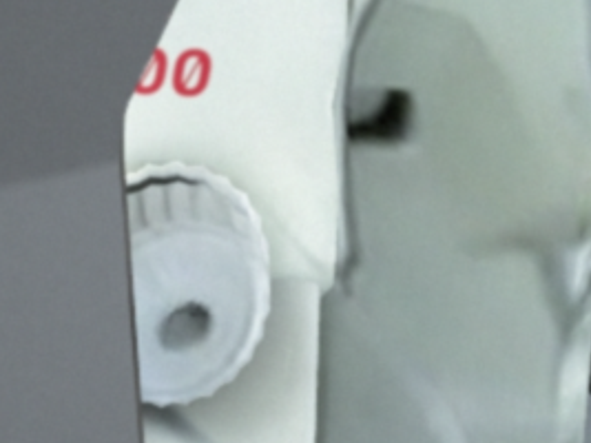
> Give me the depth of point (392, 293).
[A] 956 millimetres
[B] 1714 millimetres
[A]
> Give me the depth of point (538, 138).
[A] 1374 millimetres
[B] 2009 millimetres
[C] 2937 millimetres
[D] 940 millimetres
[D]
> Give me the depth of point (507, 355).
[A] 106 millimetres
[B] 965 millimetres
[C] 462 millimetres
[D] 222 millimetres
[B]
